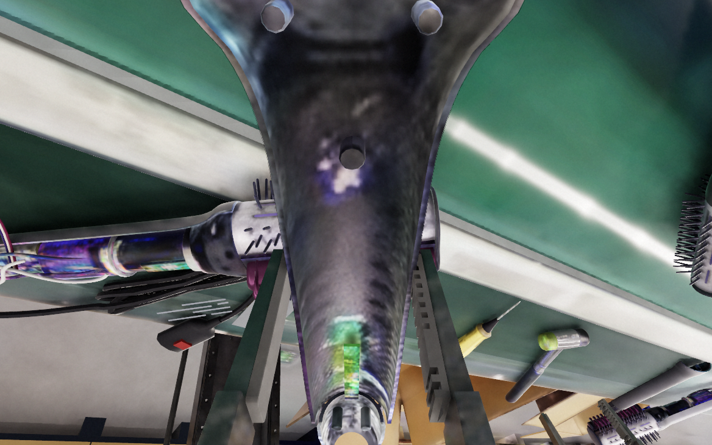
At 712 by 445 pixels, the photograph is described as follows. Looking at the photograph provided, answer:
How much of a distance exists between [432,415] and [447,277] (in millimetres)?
316

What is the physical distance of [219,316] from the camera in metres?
0.396

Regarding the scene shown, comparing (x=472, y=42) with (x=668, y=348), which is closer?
(x=472, y=42)

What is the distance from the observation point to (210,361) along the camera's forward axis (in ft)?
2.120

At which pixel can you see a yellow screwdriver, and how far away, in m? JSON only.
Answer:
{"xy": [472, 339], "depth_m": 0.484}

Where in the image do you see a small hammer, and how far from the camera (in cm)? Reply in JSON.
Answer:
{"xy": [549, 344], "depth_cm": 50.9}

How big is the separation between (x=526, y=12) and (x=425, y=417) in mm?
1094

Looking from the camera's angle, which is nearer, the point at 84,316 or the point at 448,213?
the point at 448,213

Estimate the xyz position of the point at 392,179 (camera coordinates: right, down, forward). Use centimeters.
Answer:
(1.2, -1.4, 11.9)

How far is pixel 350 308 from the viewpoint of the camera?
16.6cm

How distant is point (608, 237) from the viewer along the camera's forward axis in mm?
398

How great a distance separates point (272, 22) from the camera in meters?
0.081

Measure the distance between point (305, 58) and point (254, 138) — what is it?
0.518 ft

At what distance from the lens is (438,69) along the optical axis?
0.093 meters

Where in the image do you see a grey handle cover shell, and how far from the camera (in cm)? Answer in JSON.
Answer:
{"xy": [347, 156], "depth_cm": 11.0}

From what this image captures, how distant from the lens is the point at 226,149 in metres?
0.245

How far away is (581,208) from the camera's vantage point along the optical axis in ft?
1.175

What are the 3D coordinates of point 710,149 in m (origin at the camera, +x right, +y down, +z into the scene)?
(0.312, -0.065, 0.323)

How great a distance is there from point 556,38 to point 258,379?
262mm

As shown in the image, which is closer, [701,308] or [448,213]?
[448,213]
